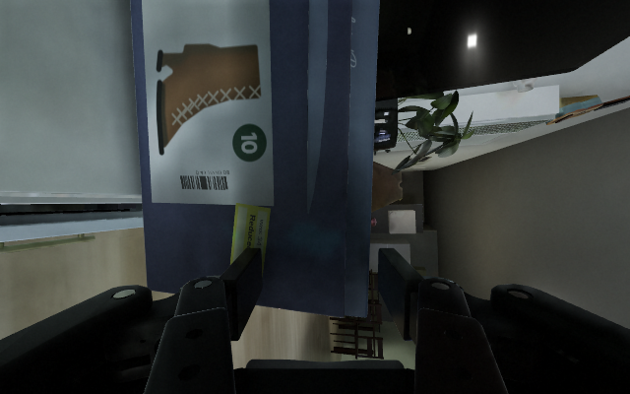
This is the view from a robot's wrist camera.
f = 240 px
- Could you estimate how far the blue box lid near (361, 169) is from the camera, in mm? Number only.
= 117
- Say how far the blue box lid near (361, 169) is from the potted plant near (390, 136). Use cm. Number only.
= 76
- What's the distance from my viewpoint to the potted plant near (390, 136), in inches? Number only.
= 32
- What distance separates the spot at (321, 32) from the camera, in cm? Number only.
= 11
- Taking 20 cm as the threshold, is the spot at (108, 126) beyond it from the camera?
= No
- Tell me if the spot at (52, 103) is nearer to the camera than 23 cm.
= Yes
